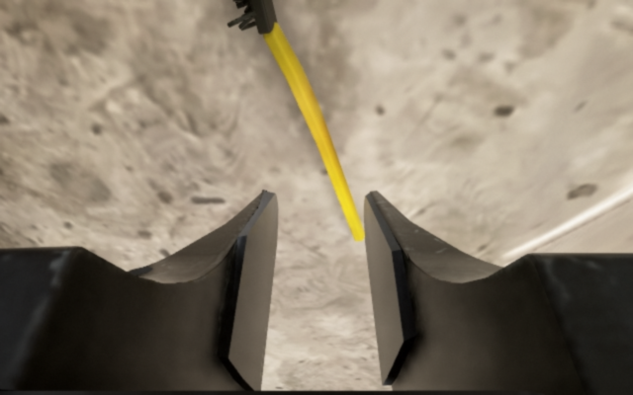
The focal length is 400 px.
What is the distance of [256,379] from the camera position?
0.369ft

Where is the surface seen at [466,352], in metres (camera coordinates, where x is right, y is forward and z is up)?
(0.020, 0.053, -0.021)

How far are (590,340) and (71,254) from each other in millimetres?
43

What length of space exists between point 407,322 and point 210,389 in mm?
41

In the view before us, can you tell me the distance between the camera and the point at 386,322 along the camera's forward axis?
0.105 meters

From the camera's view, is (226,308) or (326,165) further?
(326,165)

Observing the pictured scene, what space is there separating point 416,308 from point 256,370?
56 millimetres

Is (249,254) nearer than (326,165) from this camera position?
Yes

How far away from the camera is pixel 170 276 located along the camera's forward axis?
0.236ft

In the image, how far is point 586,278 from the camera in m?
0.033

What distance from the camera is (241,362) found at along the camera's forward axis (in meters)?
0.093

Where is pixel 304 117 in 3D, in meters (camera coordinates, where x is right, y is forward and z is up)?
(-0.006, 0.178, 0.036)

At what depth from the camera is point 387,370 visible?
4.23 inches

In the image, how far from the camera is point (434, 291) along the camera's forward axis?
66mm

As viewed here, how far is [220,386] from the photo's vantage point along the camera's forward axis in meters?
0.084

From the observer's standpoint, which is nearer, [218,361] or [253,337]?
[218,361]

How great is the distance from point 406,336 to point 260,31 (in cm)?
11.7
